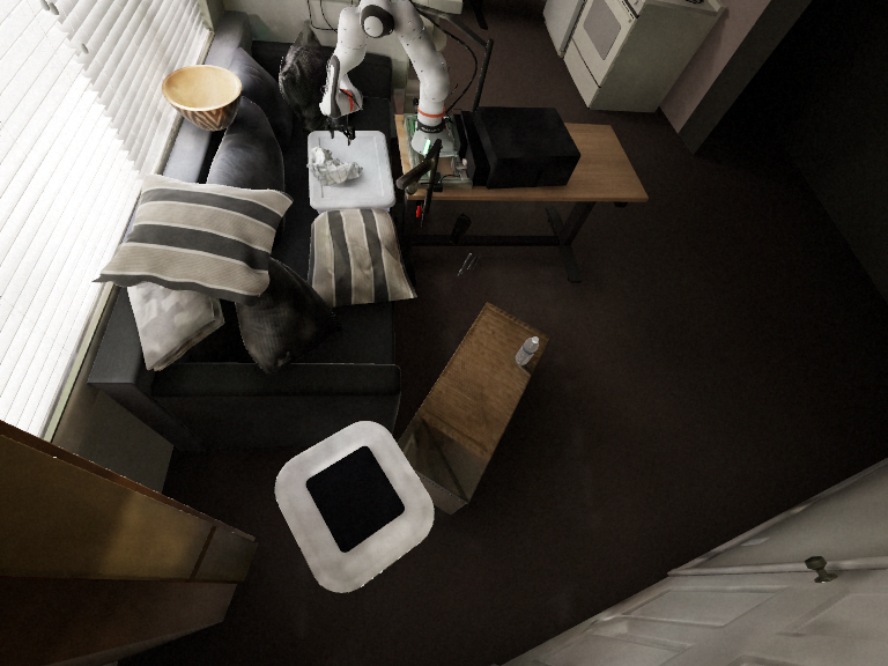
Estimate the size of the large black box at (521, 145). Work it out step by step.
Physical span: about 56.0 cm
Opposite edges: (458, 149), (575, 143)
Span in pixels = sqrt((575 - 458)^2 + (149 - 143)^2) = 117 px
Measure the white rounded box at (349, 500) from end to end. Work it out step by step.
Physical span: about 40.3 cm
Opposite edges: (316, 444), (389, 565)
Span in pixels = sqrt((389 - 316)^2 + (565 - 444)^2) = 141 px
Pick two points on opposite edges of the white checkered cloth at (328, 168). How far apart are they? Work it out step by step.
Physical span: about 20.8 cm
Opposite edges: (310, 159), (350, 179)
Span in pixels = sqrt((350 - 310)^2 + (179 - 159)^2) = 45 px
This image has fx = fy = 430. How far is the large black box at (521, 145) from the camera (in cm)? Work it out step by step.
Depth = focal length * physical span / span in pixels = 430 * 56.0 / 117 = 205.8 cm
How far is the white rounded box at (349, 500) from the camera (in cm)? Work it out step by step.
Depth = focal length * physical span / span in pixels = 430 * 40.3 / 141 = 122.9 cm
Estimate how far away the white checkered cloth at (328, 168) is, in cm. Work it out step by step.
Depth = focal length * physical span / span in pixels = 430 * 20.8 / 45 = 198.8 cm
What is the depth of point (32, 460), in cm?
56.7
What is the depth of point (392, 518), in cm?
125.5
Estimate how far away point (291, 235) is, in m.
2.12
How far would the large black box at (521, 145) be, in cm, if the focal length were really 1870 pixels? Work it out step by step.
Depth = focal length * physical span / span in pixels = 1870 * 56.0 / 117 = 895.0 cm
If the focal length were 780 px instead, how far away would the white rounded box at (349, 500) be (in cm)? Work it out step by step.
Depth = focal length * physical span / span in pixels = 780 * 40.3 / 141 = 222.9 cm
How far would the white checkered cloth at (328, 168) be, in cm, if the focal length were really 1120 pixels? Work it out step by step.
Depth = focal length * physical span / span in pixels = 1120 * 20.8 / 45 = 517.7 cm
